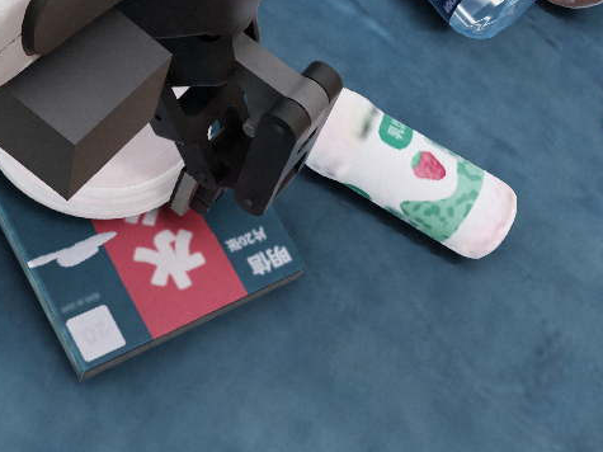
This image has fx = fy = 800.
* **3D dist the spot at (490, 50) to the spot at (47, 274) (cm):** 25.8
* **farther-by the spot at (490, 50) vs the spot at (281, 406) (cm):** 10.1
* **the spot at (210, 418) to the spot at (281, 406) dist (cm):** 2.9
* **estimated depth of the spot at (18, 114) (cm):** 13.7
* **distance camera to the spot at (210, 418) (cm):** 31.3
